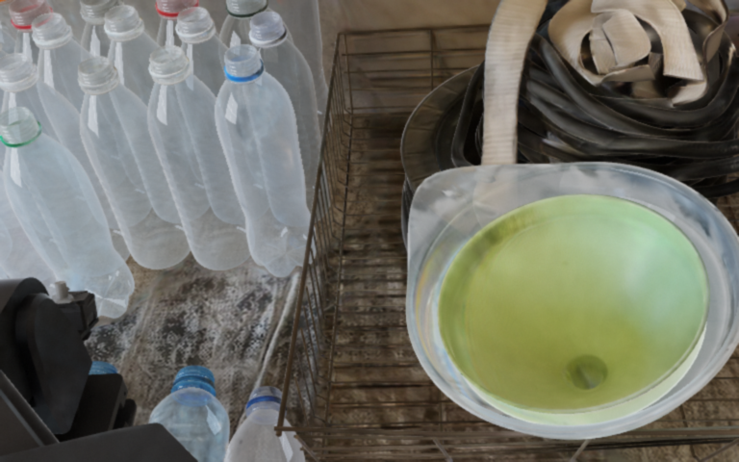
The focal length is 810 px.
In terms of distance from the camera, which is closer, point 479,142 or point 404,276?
point 479,142

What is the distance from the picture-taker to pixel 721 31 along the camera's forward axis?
0.624 m

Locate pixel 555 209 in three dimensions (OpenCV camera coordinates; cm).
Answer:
(13.1, -1.5, 56.7)

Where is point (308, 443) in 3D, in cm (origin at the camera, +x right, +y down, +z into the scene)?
(-4.7, 16.5, 62.8)

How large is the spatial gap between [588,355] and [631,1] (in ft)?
0.852

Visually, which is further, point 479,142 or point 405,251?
point 405,251

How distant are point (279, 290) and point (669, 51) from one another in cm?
38.3

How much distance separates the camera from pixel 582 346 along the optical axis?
1.910 ft

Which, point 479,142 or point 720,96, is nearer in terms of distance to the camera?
point 720,96

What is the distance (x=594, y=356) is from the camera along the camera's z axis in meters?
0.579

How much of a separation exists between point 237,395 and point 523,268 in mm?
258

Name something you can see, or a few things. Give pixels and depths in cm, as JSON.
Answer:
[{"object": "standing bottle", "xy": [248, 120], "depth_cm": 61.2}, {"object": "wire basket", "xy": [700, 431], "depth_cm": 48.9}, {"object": "beige strap", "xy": [616, 19], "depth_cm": 56.9}]

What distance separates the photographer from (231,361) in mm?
687

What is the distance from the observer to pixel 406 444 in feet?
2.036

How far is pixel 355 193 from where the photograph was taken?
2.689 ft

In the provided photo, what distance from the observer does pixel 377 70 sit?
0.876 m

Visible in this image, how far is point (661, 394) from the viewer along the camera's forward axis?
0.461 meters

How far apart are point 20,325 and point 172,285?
0.318 meters
